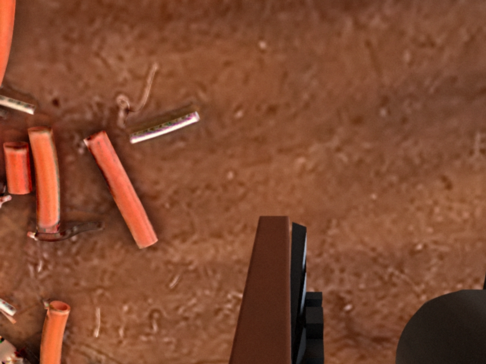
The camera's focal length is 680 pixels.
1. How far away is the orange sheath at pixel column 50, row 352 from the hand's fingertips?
about 197 mm
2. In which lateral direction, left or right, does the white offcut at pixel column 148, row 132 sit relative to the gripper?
left
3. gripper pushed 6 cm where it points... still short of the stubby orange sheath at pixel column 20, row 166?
yes
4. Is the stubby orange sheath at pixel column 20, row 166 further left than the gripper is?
yes
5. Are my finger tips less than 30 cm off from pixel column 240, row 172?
yes
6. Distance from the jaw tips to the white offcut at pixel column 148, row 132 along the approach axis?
about 132 mm
